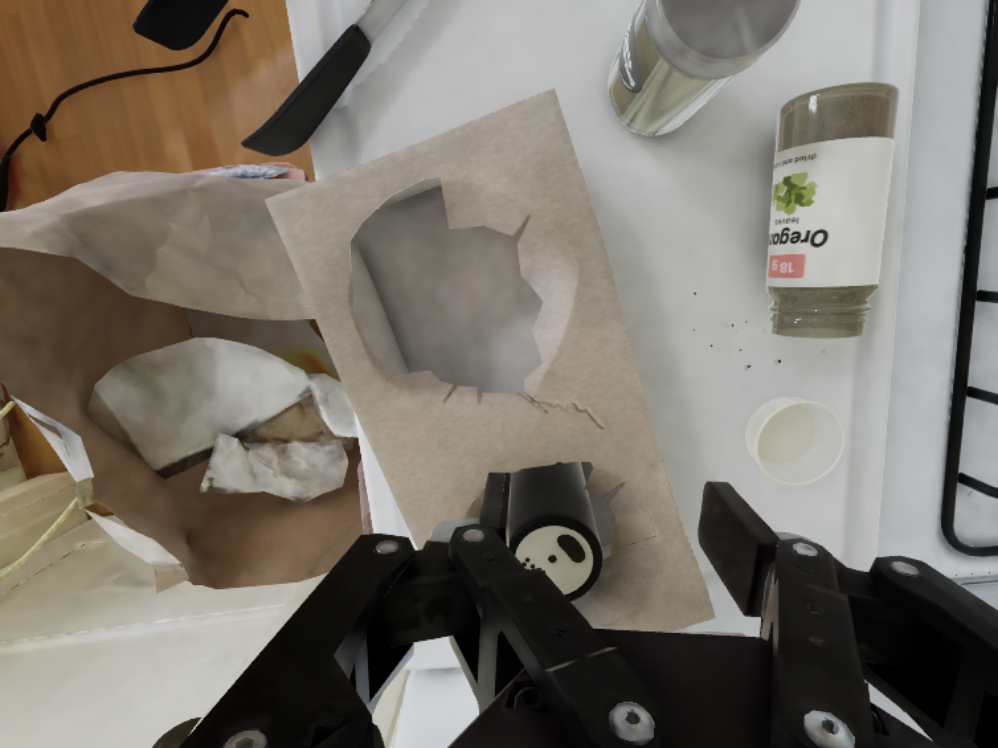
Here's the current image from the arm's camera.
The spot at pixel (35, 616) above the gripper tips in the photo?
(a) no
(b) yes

(a)

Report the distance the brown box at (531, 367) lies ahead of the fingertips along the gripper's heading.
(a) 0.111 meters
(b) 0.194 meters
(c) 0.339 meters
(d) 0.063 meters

(a)

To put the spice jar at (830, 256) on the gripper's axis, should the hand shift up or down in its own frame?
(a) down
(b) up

(b)

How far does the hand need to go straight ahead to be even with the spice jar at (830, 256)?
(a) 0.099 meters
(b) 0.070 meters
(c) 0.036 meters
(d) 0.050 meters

(b)

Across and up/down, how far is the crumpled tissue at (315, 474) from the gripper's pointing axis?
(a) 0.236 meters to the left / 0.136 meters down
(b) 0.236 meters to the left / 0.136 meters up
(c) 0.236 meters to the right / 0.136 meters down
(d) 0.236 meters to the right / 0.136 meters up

(a)

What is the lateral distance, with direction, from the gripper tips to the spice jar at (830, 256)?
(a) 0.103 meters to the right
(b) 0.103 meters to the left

(a)

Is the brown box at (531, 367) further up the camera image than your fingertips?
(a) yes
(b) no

(a)

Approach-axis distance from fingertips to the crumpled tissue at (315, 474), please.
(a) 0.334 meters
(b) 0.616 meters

(a)

